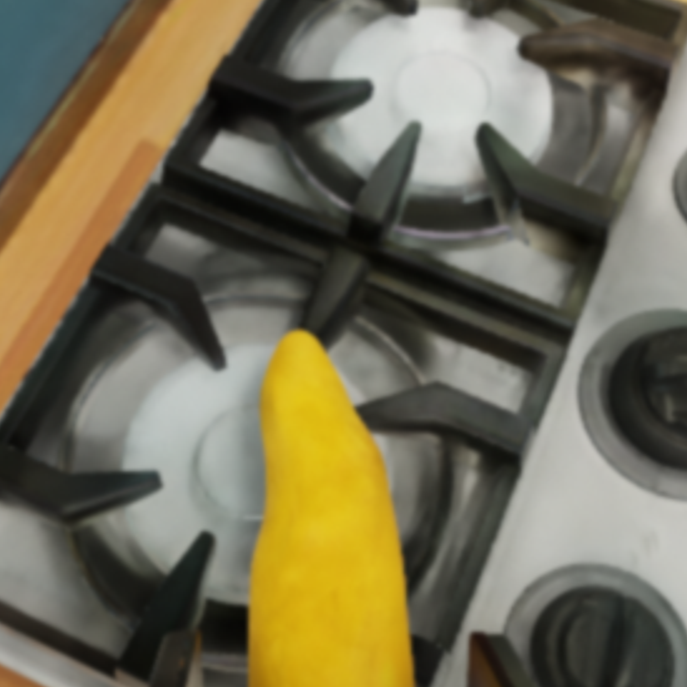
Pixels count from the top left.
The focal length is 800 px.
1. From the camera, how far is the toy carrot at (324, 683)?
5.8 in
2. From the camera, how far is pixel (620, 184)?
10.3 in
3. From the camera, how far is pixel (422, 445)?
9.1 in
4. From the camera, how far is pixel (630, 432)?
9.1 in
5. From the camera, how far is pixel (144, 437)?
8.6 in
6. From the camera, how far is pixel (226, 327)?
9.6 in
